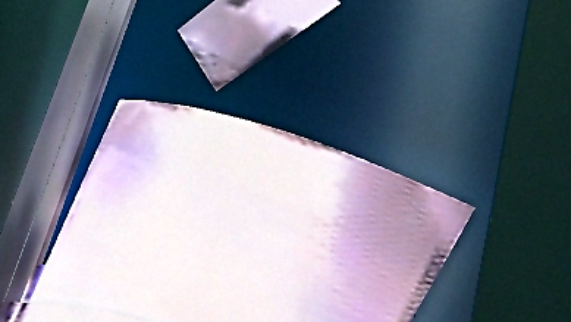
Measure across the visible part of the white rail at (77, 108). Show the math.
Real span ≈ 3.9 cm
Edges: (51, 99), (95, 115)
Apparent span = √((95 - 51)² + (115 - 99)²) = 47 px
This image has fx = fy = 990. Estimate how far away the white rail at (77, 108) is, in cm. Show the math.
Distance = focal length × real span / apparent span = 990 × 3.9 / 47 = 82.1 cm
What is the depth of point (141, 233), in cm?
84.6
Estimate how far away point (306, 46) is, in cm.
93.3
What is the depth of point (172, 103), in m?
0.898
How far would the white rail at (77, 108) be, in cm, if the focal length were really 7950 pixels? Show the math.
Distance = focal length × real span / apparent span = 7950 × 3.9 / 47 = 659.7 cm
